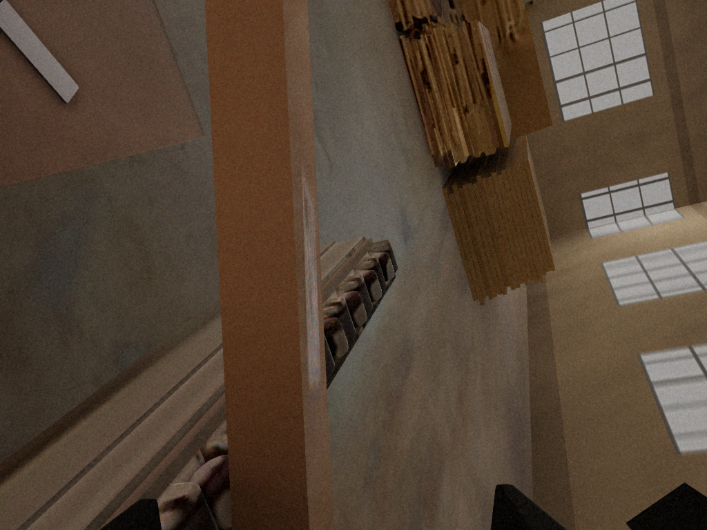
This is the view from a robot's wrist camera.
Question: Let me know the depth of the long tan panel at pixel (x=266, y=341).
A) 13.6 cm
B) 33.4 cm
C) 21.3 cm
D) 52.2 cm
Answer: A) 13.6 cm

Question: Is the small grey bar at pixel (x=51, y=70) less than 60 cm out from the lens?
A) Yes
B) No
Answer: A) Yes

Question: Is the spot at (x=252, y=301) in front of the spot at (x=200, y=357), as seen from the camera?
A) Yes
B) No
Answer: A) Yes

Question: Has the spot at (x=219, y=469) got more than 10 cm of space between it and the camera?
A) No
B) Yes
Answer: B) Yes

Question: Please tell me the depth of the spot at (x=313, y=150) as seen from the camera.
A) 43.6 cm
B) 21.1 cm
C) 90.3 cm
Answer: B) 21.1 cm

